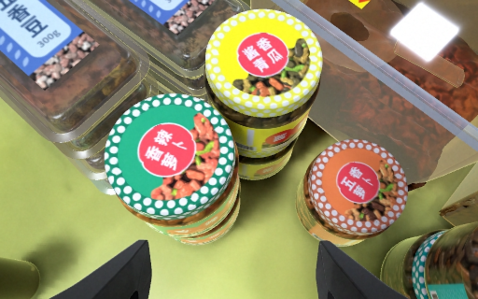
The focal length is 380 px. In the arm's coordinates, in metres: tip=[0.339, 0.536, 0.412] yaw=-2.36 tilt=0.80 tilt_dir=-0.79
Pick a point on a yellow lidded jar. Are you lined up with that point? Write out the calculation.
Yellow lidded jar: at (273, 78)
Going straight down, the gripper lands at: (236, 281)
Gap right in the image ≈ 0.028 m
Gap up in the image ≈ 0.149 m
Image right, in the arm's axes = (cos(yaw), sin(yaw)) = (cos(-2.36), sin(-2.36)) = (-0.710, -0.704)
Image up, in the arm's axes = (-sin(yaw), cos(yaw)) = (0.704, -0.710)
Move = gap right · image right + gap up · image up = 0.028 · (-0.710, -0.704) + 0.149 · (0.704, -0.710) = (0.085, -0.126) m
New position = tip + move = (0.339, 0.536) + (0.085, -0.126) = (0.424, 0.410) m
Length of the move = √(0.085² + (-0.126)²) = 0.152 m
Lined up (within 0.02 m)? 0.152 ≥ 0.02, so no
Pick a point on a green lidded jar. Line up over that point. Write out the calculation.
Green lidded jar: at (217, 211)
Going straight down, the gripper lands at: (236, 281)
Gap right in the image ≈ -0.015 m
Gap up in the image ≈ 0.050 m
Image right, in the arm's axes = (cos(yaw), sin(yaw)) = (cos(-2.36), sin(-2.36)) = (-0.710, -0.704)
Image up, in the arm's axes = (-sin(yaw), cos(yaw)) = (0.704, -0.710)
Move = gap right · image right + gap up · image up = -0.015 · (-0.710, -0.704) + 0.050 · (0.704, -0.710) = (0.046, -0.025) m
New position = tip + move = (0.339, 0.536) + (0.046, -0.025) = (0.385, 0.511) m
Length of the move = √(0.046² + (-0.025)²) = 0.052 m
Lined up already (within 0.02 m)? 0.052 ≥ 0.02, so no
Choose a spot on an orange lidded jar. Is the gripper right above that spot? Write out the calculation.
Orange lidded jar: at (334, 236)
Going straight down, the gripper lands at: (236, 281)
Gap right in the image ≈ 0.103 m
Gap up in the image ≈ 0.044 m
Image right, in the arm's axes = (cos(yaw), sin(yaw)) = (cos(-2.36), sin(-2.36)) = (-0.710, -0.704)
Image up, in the arm's axes = (-sin(yaw), cos(yaw)) = (0.704, -0.710)
Move = gap right · image right + gap up · image up = 0.103 · (-0.710, -0.704) + 0.044 · (0.704, -0.710) = (-0.042, -0.104) m
New position = tip + move = (0.339, 0.536) + (-0.042, -0.104) = (0.297, 0.432) m
Length of the move = √((-0.042)² + (-0.104)²) = 0.112 m
Lined up (within 0.02 m)? 0.112 ≥ 0.02, so no
